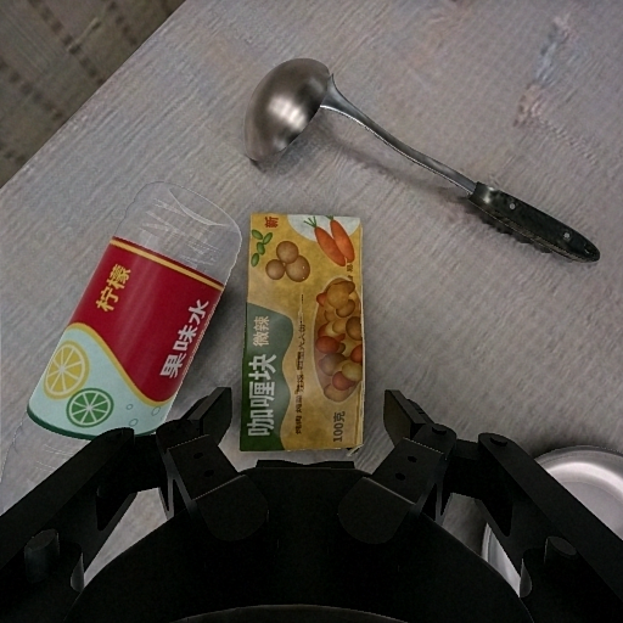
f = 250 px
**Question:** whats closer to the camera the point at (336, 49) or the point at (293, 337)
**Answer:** The point at (293, 337).

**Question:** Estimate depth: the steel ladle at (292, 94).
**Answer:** About 14.8 cm.

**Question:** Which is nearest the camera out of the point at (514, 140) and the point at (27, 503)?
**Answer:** The point at (27, 503).

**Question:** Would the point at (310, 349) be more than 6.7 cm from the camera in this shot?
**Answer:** Yes.

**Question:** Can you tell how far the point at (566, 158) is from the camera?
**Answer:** About 19.3 cm.

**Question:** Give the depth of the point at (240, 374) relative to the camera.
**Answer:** About 17.5 cm.

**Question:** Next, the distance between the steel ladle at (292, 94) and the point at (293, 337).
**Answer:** About 14.3 cm.

